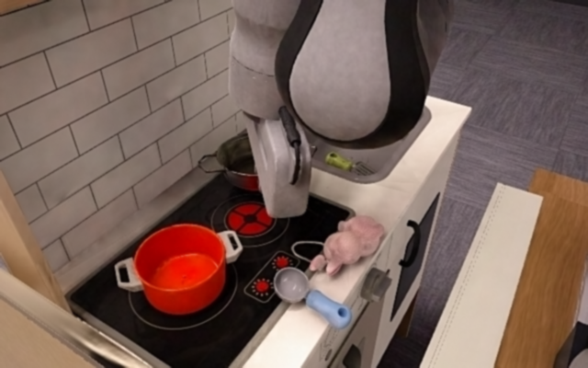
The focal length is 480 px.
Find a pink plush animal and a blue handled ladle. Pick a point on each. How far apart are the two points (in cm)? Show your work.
Pink plush animal: pixel (355, 245), depth ≈ 48.9 cm
Blue handled ladle: pixel (287, 279), depth ≈ 47.4 cm
Difference across the image ≈ 7.6 cm
Depth difference = 48.9 − 47.4 = 1.5 cm
Straight-line distance = √(difference across the image² + depth difference²) = √(7.6² + 1.5²) = 7.7 cm
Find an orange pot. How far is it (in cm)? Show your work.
Position in the image: (172, 266)
Edges: (154, 306), (195, 224)
Apparent span = √((195 − 154)² + (306 − 224)²) = 92 px
True span ≈ 8.8 cm
Distance from the camera = focal length × true span / apparent span = 480 × 8.8 / 92 = 45.9 cm
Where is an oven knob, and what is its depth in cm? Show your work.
Position in the image: (378, 289)
Edges: (368, 300), (383, 271)
Apparent span = √((383 − 368)² + (300 − 271)²) = 33 px
True span ≈ 3.8 cm
Distance from the camera = focal length × true span / apparent span = 480 × 3.8 / 33 = 55.3 cm
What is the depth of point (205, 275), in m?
0.484
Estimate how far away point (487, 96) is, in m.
2.114
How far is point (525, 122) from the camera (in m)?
1.942
